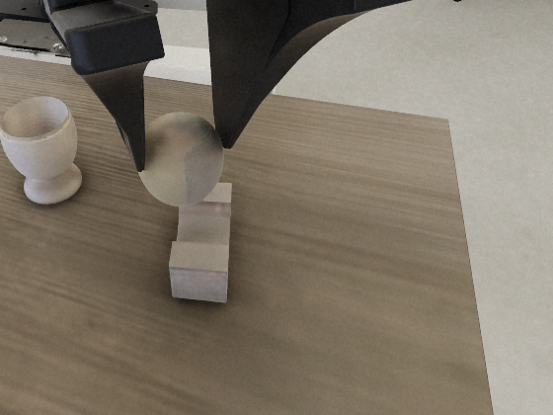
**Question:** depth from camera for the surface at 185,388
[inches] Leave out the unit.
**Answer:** 9.4

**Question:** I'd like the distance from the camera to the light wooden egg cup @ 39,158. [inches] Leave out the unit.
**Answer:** 10.5

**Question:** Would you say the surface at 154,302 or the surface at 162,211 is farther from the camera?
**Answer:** surface at 162,211

